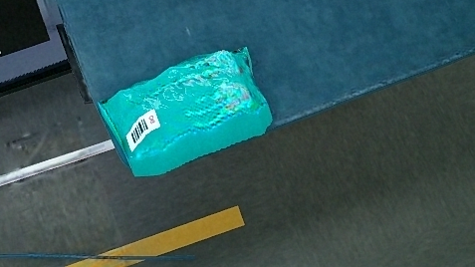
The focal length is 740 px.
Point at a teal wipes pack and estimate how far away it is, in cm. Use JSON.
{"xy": [210, 118], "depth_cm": 91.9}
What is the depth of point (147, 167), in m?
0.923
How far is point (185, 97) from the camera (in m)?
0.910
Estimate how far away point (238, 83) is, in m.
0.928
